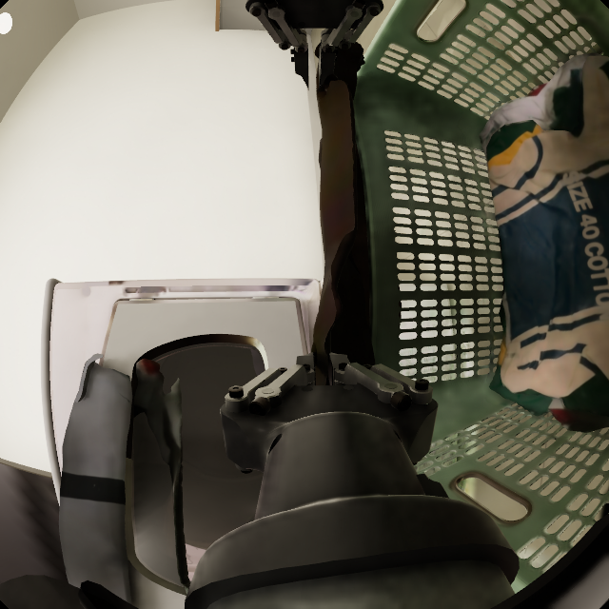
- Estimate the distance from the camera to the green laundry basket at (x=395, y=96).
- About 13.9 inches from the camera.
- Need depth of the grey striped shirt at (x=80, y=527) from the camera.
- I'd say 8.2 inches.
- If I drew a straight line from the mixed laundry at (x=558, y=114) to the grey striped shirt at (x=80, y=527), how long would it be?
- That's roughly 31.9 inches.
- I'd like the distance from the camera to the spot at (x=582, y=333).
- Depth: 9.7 inches.
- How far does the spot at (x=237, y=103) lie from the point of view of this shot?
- 61.9 inches.
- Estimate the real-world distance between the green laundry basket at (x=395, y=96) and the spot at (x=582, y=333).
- Estimated: 16.7 inches.
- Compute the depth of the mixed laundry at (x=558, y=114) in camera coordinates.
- About 8.8 inches from the camera.
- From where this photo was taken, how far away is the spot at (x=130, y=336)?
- Around 17.0 inches.
